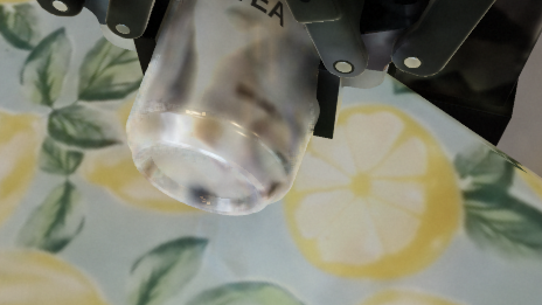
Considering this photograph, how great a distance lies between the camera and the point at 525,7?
0.45 m

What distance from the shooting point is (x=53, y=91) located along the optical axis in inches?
12.78

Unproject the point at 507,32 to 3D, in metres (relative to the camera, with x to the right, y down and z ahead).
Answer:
(0.151, -0.077, 0.472)

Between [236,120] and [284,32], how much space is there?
38 mm

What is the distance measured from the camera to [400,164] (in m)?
0.31

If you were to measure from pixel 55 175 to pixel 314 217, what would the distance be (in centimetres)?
11.3

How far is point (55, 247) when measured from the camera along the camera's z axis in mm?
286

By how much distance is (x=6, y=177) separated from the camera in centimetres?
30.2

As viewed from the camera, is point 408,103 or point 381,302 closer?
point 381,302

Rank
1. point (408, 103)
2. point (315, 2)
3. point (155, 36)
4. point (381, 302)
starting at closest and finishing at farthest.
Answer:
point (315, 2), point (155, 36), point (381, 302), point (408, 103)

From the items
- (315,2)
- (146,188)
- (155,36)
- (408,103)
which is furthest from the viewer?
(408,103)

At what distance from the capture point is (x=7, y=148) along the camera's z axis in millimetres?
309

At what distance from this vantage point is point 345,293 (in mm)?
277

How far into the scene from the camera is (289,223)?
0.29m

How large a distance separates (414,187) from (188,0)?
13.5 centimetres

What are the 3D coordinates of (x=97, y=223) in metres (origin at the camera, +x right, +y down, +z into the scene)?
(-0.072, 0.030, 0.291)

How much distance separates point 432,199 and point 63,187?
0.510 feet

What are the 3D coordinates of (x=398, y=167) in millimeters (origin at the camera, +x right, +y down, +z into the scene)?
(54, 6, 305)

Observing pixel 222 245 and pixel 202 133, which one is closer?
pixel 202 133

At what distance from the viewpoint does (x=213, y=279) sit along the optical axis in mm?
279

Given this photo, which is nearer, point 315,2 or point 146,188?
point 315,2

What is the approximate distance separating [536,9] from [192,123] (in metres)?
0.33

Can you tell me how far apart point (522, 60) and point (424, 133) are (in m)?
0.21
